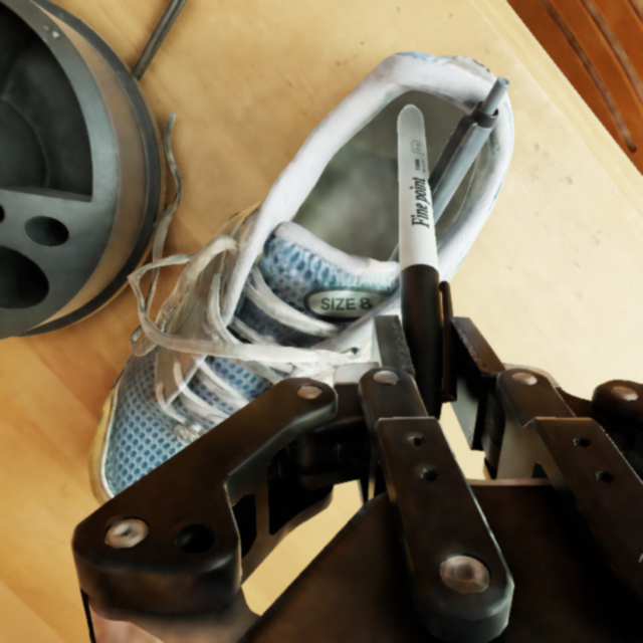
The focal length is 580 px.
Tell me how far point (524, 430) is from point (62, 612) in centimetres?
34.8

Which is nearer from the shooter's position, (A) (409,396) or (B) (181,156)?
(A) (409,396)

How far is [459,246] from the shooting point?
216 mm

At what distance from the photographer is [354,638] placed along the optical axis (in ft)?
0.228

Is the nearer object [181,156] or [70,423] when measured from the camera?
[181,156]

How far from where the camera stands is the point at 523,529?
0.087 metres

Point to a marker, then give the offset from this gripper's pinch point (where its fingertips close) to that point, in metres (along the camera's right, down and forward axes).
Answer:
(413, 165), offset (0.004, -0.063, 0.034)

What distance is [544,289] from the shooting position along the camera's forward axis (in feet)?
0.977

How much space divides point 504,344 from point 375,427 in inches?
8.62

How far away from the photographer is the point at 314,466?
0.123 metres

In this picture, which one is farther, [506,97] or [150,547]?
[506,97]

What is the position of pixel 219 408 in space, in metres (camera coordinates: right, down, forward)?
(-0.043, 0.036, 0.243)

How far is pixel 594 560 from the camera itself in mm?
79

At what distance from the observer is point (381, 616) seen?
0.072m

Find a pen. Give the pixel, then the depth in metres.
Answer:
(477, 127), 0.181 metres

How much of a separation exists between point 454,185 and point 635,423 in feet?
0.364

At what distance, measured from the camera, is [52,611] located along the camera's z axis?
0.352 meters

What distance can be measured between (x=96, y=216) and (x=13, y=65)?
3.59 inches

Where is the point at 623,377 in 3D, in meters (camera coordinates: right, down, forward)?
(0.158, 0.029, 0.304)
